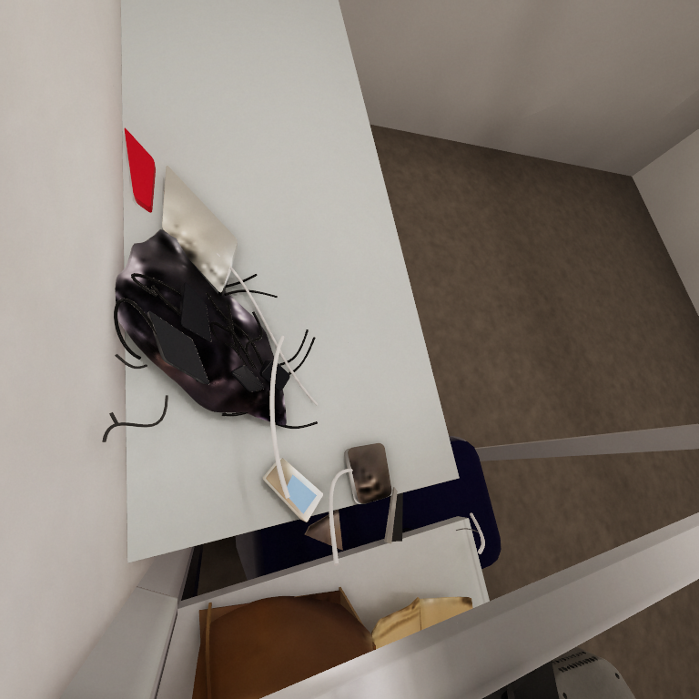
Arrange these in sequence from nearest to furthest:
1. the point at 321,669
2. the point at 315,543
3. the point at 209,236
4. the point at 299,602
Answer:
the point at 321,669
the point at 299,602
the point at 209,236
the point at 315,543

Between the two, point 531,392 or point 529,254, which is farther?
point 529,254

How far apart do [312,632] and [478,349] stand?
1398 mm

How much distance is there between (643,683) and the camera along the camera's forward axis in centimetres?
132.0

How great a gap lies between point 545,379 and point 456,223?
860mm

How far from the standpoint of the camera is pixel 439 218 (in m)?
1.737

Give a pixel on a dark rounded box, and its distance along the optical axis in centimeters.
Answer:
(363, 481), 42.7 centimeters

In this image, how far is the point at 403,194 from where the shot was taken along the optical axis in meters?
1.706

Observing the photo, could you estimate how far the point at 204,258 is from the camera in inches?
17.29

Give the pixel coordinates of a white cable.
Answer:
(272, 377)

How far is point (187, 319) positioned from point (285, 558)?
36.8 cm

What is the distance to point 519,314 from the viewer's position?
171.7 cm

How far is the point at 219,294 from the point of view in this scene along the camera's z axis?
437 millimetres

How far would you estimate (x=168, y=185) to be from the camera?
0.454 meters

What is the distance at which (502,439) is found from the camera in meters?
1.451

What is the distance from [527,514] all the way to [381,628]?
4.179 ft

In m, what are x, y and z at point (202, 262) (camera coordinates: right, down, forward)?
(-0.181, -0.107, 0.437)

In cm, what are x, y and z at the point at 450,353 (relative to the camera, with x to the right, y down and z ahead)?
(42.8, 1.7, 149.9)

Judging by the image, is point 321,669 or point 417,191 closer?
point 321,669
